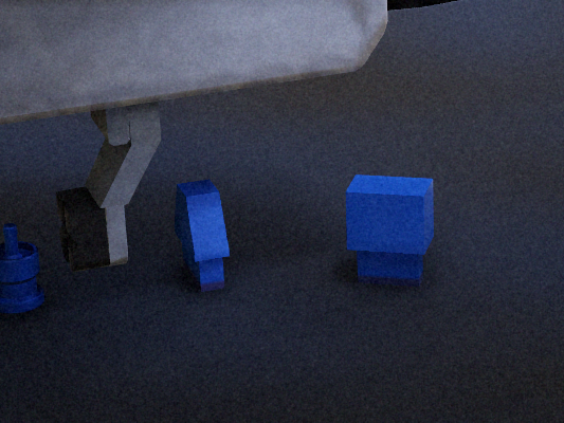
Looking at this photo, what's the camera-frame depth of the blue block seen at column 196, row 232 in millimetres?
Approx. 566 millimeters.
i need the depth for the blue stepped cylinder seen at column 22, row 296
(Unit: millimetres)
Approx. 565 millimeters.
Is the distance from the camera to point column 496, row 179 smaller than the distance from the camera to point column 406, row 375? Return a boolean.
False
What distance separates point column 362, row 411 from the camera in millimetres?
Approx. 506 millimeters.
